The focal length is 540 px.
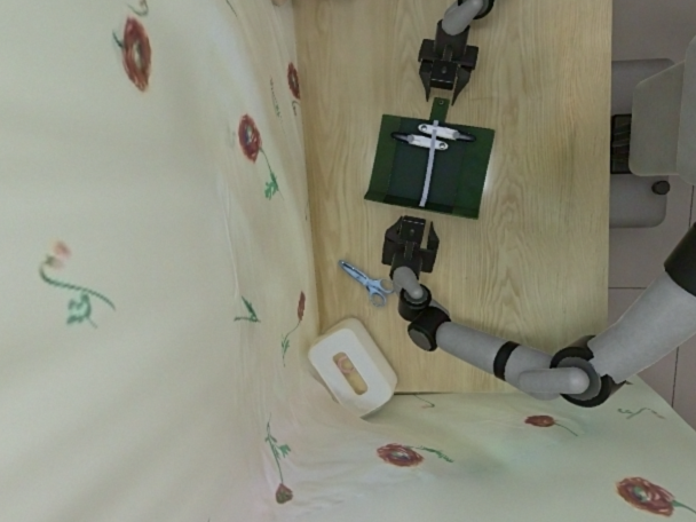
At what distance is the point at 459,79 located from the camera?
980mm

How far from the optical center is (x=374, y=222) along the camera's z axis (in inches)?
44.96

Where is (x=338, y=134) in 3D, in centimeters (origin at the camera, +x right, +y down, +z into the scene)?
(-1.9, -25.8, 112.8)

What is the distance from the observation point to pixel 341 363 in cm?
119.2

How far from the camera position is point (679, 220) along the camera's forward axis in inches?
67.89

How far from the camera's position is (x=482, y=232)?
1.109 m

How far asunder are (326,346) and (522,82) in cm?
64.5

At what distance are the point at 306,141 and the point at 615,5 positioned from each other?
1170mm

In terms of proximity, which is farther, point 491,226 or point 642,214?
point 642,214

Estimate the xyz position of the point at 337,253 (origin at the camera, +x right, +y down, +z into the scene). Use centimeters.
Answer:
(-2.2, -1.5, 116.5)

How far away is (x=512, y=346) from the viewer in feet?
2.730

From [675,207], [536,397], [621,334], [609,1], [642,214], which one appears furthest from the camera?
[675,207]

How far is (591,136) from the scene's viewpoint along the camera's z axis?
1.049m

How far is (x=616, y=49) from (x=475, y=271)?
3.420 ft

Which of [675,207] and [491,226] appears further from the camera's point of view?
[675,207]

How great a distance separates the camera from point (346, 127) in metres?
1.124

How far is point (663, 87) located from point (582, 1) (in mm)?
271

